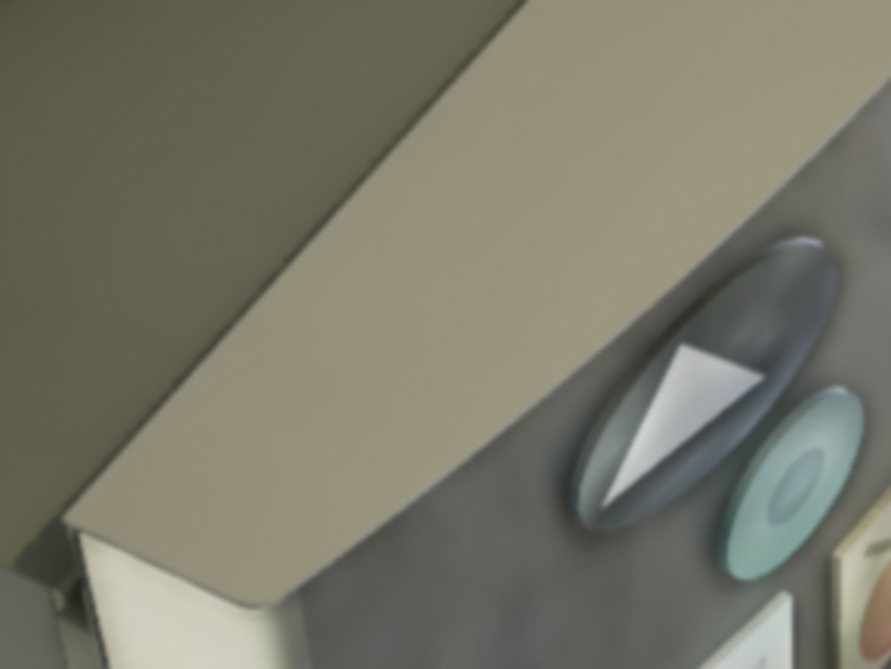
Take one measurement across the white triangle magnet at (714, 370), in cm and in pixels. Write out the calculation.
Actual size ≈ 9.4 cm
Edges: (582, 522), (823, 247)
Size in the image = √((823 - 582)² + (522 - 247)²) = 366 px
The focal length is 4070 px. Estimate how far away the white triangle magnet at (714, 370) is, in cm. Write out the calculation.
Depth = focal length · actual size / size in the image = 4070 · 9.4 / 366 = 104.5 cm
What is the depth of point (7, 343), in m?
1.03
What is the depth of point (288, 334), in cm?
95.8
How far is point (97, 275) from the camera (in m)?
1.04
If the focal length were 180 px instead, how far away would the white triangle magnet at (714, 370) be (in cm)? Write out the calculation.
Depth = focal length · actual size / size in the image = 180 · 9.4 / 366 = 4.6 cm
